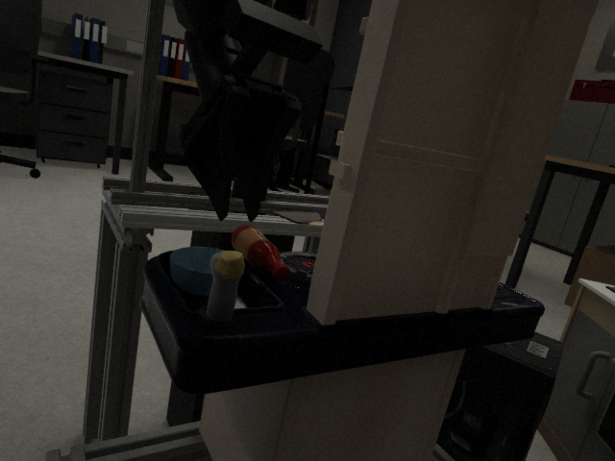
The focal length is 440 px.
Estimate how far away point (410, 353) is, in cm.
43.1
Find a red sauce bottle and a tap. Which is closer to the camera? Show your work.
Red sauce bottle: at (253, 243), depth ≈ 45.6 cm
Tap: at (224, 301), depth ≈ 32.7 cm
Compare the depths: 32.7 < 45.6
Closer to the camera: tap
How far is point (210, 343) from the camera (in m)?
0.31
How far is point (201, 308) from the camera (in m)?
0.35
